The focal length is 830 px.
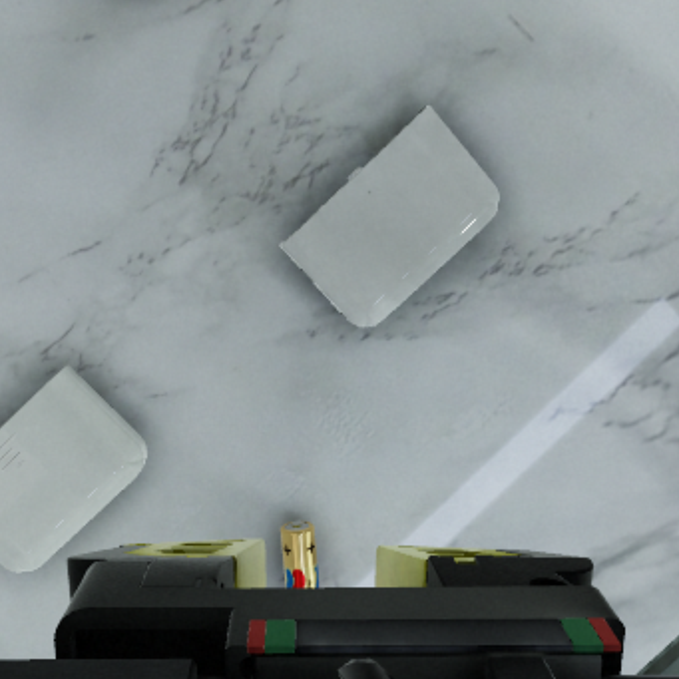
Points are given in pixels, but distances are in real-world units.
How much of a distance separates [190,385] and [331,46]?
0.330 feet

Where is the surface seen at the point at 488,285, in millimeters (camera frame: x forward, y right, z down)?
(247, 43, -14)

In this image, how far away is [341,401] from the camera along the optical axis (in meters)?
0.25

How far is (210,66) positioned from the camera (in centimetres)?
23.1

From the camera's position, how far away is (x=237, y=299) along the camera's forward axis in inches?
9.41

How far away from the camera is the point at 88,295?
0.23 m

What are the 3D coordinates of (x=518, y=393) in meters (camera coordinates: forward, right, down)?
(0.252, 0.053, 0.017)

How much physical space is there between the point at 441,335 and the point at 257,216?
2.48 inches

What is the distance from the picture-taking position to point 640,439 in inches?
10.15

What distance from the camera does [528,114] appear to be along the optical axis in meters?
0.24

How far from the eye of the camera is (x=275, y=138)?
0.772 ft

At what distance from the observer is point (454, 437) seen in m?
0.25

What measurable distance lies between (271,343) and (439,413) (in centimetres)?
5.4

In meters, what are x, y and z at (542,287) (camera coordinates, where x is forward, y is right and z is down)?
(0.249, 0.059, -0.014)

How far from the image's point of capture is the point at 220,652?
0.10 meters
